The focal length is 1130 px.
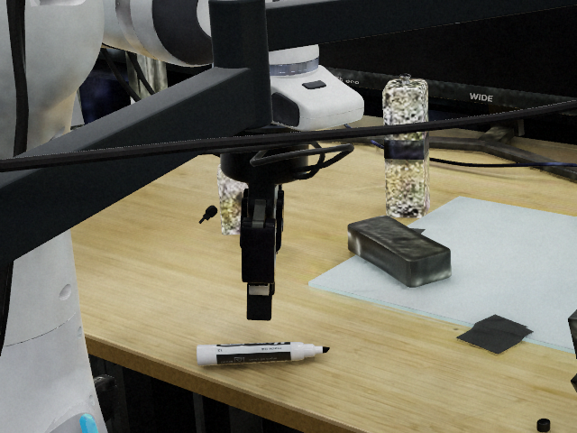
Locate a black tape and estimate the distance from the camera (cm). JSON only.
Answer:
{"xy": [494, 334], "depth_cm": 100.6}

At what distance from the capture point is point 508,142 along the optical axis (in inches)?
61.58

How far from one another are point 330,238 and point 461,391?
14.65 inches

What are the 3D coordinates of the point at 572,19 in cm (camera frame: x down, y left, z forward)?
(-24.5, -35.3, 140.7)

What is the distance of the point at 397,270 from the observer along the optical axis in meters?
1.121

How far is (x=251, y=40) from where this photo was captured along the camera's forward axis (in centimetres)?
51.1

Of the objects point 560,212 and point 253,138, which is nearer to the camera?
point 253,138

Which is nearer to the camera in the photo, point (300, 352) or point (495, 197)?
point (300, 352)

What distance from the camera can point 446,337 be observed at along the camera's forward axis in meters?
1.011

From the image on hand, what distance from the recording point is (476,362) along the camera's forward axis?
3.163ft

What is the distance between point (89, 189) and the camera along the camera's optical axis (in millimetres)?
412

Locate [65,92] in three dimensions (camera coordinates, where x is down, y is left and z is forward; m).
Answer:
(-0.064, 0.115, 0.586)

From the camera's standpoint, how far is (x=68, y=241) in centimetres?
69.4

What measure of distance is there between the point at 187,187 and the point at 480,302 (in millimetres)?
516

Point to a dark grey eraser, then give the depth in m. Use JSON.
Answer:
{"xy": [408, 253], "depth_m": 1.115}

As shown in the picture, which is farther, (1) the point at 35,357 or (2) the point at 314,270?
(2) the point at 314,270

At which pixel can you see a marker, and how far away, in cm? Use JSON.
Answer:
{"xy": [218, 354], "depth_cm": 97.6}

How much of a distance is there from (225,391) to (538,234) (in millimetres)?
436

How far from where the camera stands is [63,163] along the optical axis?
336 millimetres

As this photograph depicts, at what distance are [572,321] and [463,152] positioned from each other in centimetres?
77.2
